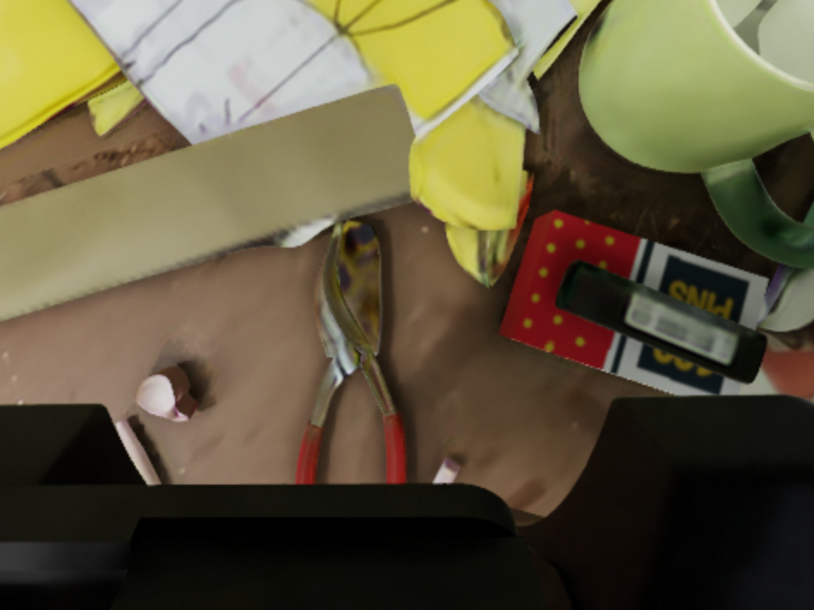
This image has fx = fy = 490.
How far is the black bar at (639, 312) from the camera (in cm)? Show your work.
Real size ≈ 7.9 cm
Edge pixels: (561, 280), (760, 362)
Size in pixels = √((760 − 561)² + (362 − 280)²) = 215 px
Depth = focal length × real size / size in pixels = 490 × 7.9 / 215 = 18.0 cm
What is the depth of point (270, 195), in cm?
22.3
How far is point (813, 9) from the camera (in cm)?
20.3
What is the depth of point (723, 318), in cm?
19.0
